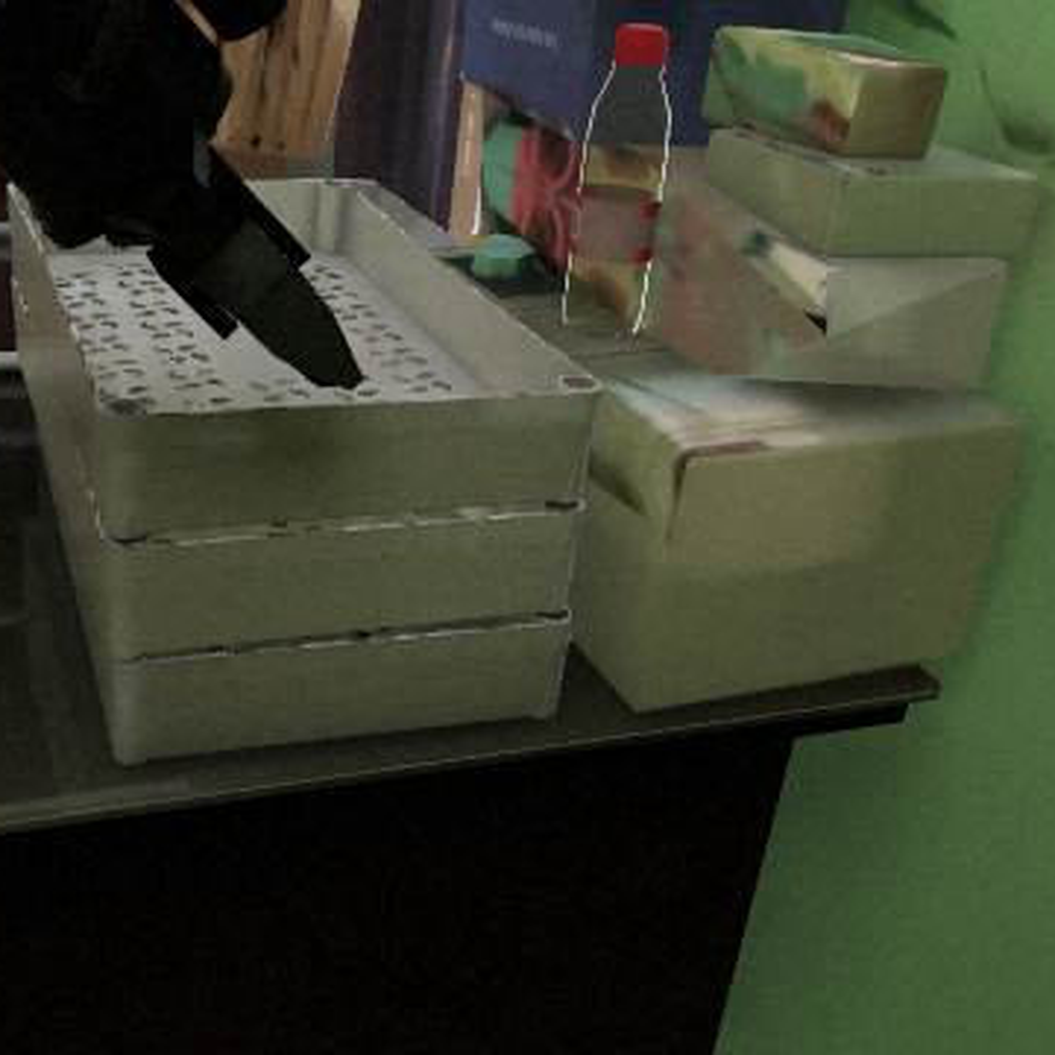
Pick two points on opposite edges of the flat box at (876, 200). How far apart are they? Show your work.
Physical size ≈ 13.8 cm
Opposite edges: (718, 188), (1034, 212)
Apparent size = √((1034 − 718)² + (212 − 188)²) = 317 px
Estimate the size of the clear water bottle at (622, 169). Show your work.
Physical size ≈ 13.0 cm
Opposite edges: (600, 336), (636, 64)
Apparent size = √((636 − 600)² + (336 − 64)²) = 274 px
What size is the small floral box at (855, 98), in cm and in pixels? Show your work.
Physical size ≈ 11.0 cm
Opposite edges: (712, 58), (934, 121)
Apparent size = √((934 − 712)² + (121 − 58)²) = 231 px
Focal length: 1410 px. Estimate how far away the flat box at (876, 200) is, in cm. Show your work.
Distance = focal length × physical size ÷ apparent size = 1410 × 13.8 ÷ 317 = 61.4 cm
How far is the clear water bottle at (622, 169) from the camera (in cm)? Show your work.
Distance = focal length × physical size ÷ apparent size = 1410 × 13.0 ÷ 274 = 66.9 cm
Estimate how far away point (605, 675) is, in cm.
66.0
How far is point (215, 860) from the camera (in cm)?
65.9
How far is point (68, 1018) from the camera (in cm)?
67.4
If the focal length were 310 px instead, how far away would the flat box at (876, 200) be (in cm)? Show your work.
Distance = focal length × physical size ÷ apparent size = 310 × 13.8 ÷ 317 = 13.5 cm
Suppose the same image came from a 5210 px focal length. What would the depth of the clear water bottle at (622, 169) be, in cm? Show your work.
Distance = focal length × physical size ÷ apparent size = 5210 × 13.0 ÷ 274 = 247.2 cm
